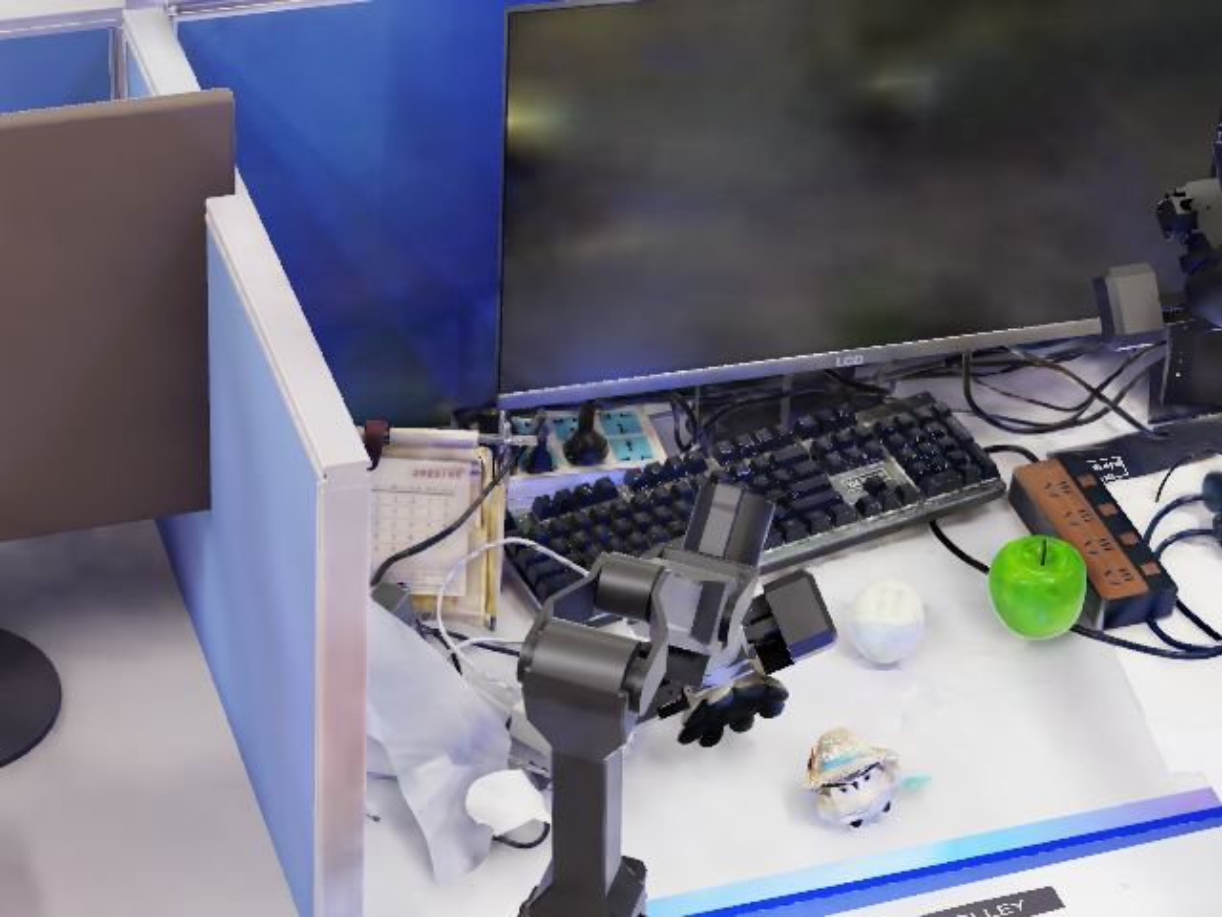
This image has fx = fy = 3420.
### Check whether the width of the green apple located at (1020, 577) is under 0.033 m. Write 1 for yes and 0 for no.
0

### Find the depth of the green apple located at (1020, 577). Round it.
2.8 m from the camera.

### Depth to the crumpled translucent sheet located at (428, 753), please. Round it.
2.6 m.

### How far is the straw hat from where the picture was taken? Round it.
It's roughly 2.6 m from the lens.

